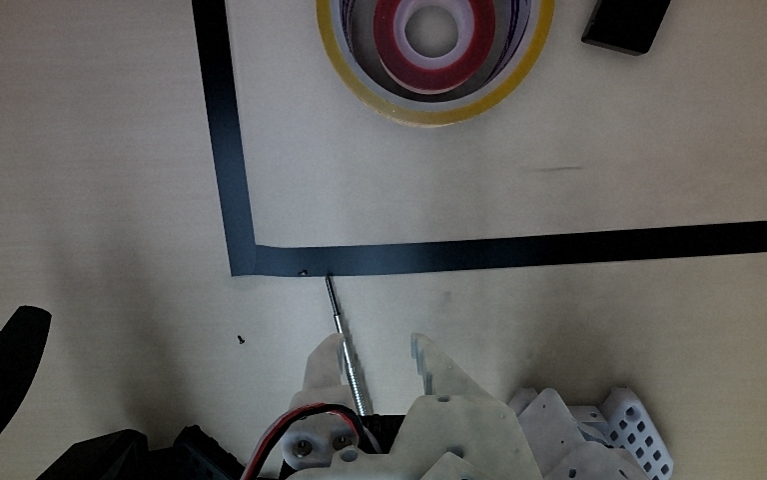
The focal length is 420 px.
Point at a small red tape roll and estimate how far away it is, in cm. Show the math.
Pixel: (389, 30)
Endpoints: (375, 47), (491, 47)
Apparent size = 491 - 375 = 116 px
Physical size ~ 5.3 cm
Depth = focal length * physical size / apparent size = 420 * 5.3 / 116 = 19.2 cm
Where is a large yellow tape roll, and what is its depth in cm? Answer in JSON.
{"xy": [337, 29], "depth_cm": 17.1}
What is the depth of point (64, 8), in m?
0.214
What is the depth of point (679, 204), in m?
0.224
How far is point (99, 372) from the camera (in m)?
0.263
